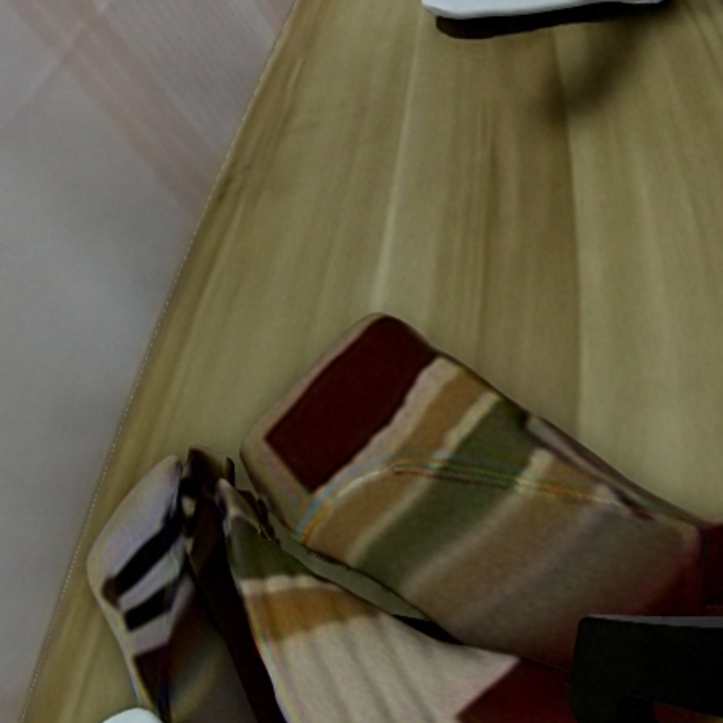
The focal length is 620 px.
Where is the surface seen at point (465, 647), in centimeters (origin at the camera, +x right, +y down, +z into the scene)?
(3.1, 8.1, 16.3)

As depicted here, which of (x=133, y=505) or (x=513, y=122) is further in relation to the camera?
(x=513, y=122)

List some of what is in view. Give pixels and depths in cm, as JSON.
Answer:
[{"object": "striped crew sock", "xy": [442, 443], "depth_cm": 21.2}]

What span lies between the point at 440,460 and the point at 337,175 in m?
0.178

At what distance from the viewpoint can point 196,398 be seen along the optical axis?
11.12 inches

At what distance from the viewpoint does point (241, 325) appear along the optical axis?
0.965ft

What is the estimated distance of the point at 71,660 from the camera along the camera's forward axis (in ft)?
0.763

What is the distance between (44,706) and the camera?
0.737ft

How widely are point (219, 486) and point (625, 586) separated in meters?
0.147

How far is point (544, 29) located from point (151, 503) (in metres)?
0.321

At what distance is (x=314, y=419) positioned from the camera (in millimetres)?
242

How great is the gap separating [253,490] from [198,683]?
80 millimetres

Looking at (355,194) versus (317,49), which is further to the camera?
(317,49)

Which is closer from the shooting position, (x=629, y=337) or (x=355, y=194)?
(x=629, y=337)

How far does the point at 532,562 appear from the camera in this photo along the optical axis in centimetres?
17.6

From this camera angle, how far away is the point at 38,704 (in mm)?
226

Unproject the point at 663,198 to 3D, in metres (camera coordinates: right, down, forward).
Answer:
(0.124, -0.062, 0.226)

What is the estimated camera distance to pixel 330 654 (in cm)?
16.4
